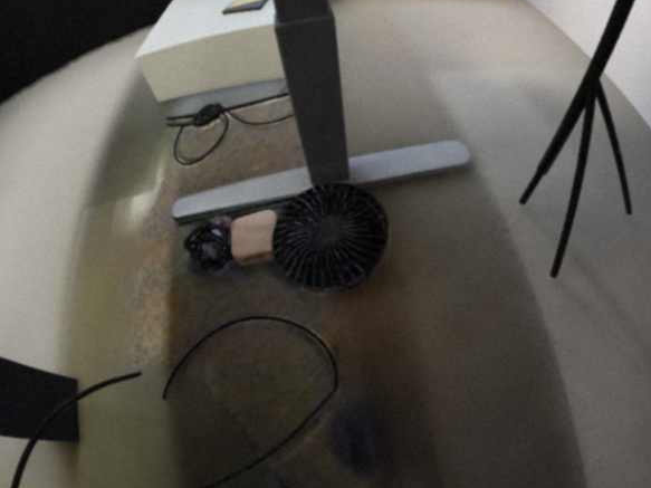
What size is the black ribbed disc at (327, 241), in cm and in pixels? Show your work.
Actual size ≈ 20.4 cm
Endpoints: (289, 280), (373, 196)
Size in the image = sqrt((373 - 289)^2 + (280 - 196)^2) = 119 px
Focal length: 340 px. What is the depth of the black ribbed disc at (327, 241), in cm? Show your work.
Depth = focal length * actual size / size in the image = 340 * 20.4 / 119 = 58.3 cm
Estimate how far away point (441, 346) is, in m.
0.544
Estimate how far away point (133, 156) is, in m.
0.810
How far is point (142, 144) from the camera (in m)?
0.832
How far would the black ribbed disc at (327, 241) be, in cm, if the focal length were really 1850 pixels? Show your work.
Depth = focal length * actual size / size in the image = 1850 * 20.4 / 119 = 317.1 cm
